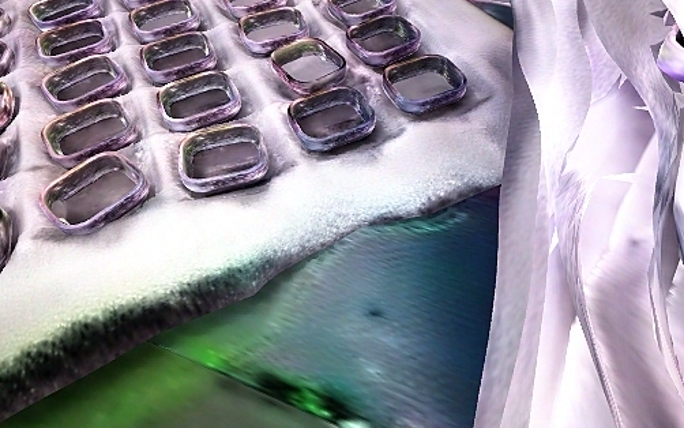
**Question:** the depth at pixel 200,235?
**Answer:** Approximately 218 millimetres.

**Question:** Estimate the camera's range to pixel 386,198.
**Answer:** Approximately 241 millimetres.

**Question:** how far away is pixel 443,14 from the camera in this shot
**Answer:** Approximately 340 millimetres.

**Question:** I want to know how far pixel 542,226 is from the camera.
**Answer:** Approximately 178 millimetres.

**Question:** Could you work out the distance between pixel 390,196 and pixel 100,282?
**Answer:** Approximately 145 millimetres.

